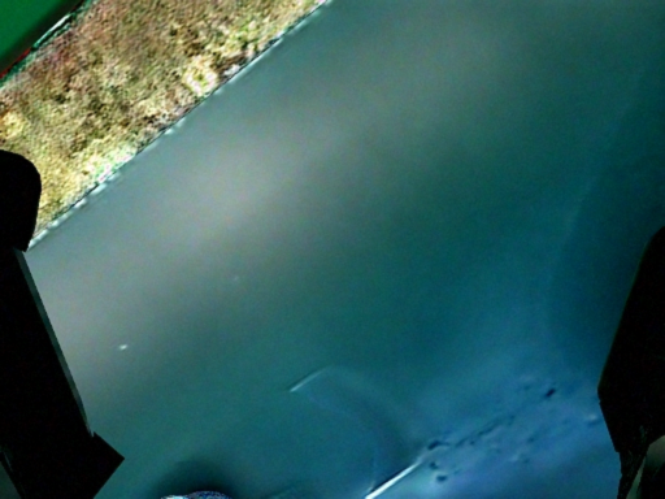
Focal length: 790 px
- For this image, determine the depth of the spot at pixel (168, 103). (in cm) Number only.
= 26.4
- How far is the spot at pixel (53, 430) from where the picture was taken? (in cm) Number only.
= 11.5
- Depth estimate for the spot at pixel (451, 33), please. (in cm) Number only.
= 25.1
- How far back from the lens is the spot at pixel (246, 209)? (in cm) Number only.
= 27.9
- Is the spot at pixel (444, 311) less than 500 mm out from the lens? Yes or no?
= Yes.
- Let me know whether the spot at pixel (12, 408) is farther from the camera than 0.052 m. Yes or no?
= Yes.
